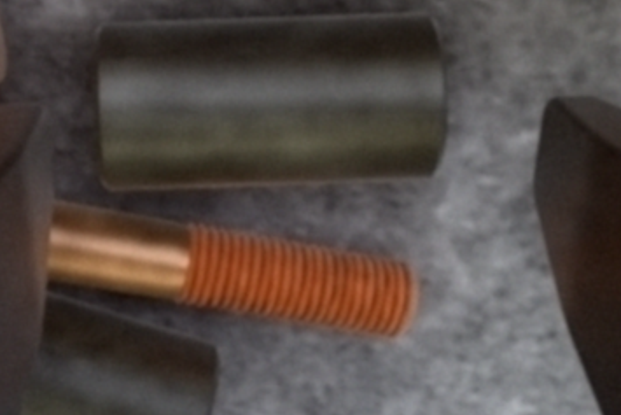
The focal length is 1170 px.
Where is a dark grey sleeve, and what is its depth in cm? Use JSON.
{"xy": [238, 81], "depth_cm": 11.8}
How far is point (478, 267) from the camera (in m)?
0.146
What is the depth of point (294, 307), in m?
0.136
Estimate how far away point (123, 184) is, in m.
0.125
